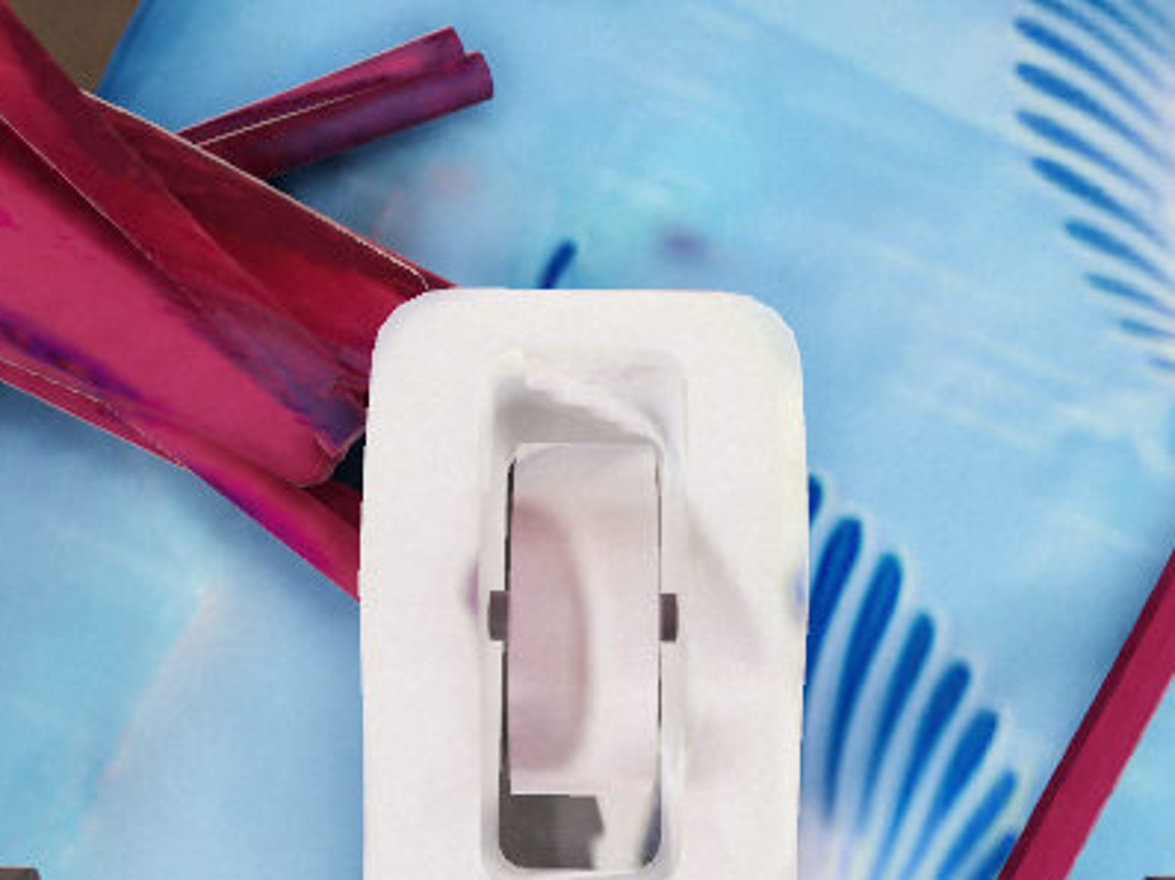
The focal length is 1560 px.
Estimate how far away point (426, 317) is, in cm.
18.2
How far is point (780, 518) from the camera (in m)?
0.173
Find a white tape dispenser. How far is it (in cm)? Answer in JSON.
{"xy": [662, 745], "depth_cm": 20.3}
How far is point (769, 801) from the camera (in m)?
0.178
